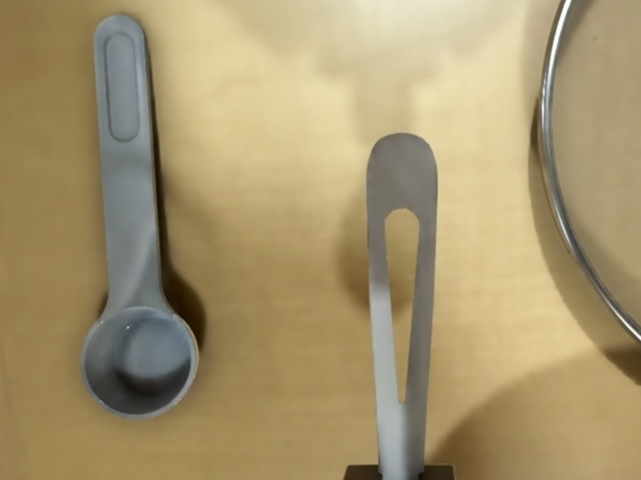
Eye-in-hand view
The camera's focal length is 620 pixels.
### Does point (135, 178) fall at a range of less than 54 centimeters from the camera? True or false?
True.

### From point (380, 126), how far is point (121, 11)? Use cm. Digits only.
10.7

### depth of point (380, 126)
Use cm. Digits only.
23.7

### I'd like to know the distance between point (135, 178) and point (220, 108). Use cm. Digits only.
4.0

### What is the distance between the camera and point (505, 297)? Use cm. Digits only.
23.2

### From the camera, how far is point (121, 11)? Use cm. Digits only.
25.1

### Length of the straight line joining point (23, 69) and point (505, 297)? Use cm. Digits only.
20.4

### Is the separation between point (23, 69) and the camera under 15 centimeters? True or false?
False.

